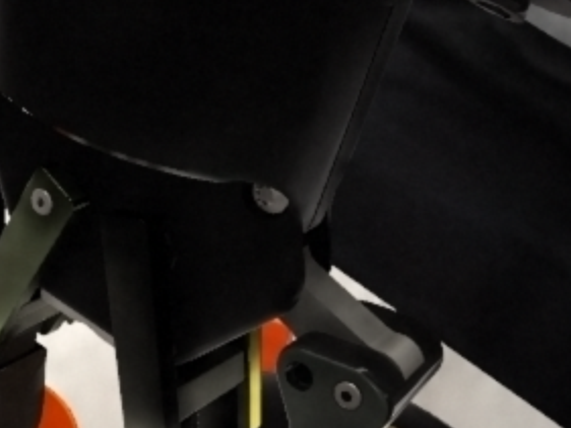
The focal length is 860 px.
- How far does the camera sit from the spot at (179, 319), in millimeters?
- 171 mm
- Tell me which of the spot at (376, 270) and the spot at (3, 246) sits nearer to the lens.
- The spot at (3, 246)
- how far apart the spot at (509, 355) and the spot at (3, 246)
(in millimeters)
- 434 mm
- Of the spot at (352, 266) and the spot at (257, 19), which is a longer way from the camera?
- The spot at (352, 266)
